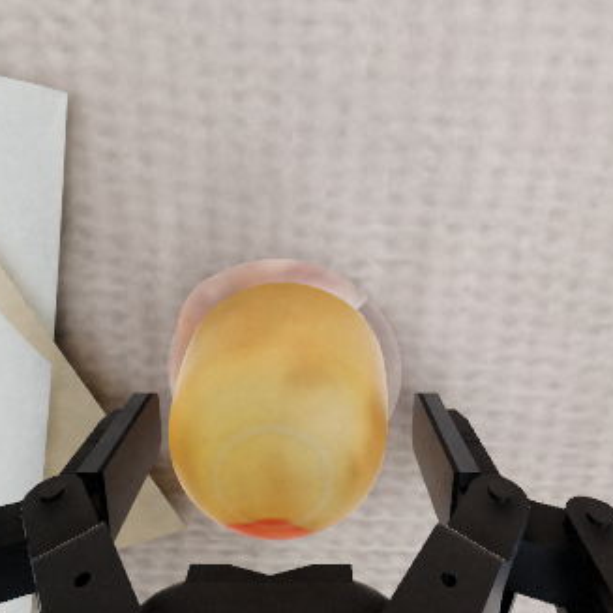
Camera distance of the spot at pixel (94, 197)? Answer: I'd say 13.9 cm.
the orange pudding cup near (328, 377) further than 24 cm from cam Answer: no
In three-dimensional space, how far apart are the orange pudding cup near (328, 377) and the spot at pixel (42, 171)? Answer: Approximately 11.5 cm.
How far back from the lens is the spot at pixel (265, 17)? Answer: I'd estimate 11.6 cm.
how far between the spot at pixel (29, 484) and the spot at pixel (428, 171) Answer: 19.7 cm or so.
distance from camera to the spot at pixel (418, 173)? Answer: The spot at pixel (418, 173) sits about 13.5 cm away.
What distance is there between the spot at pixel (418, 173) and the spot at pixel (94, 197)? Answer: Around 11.3 cm, point to point.
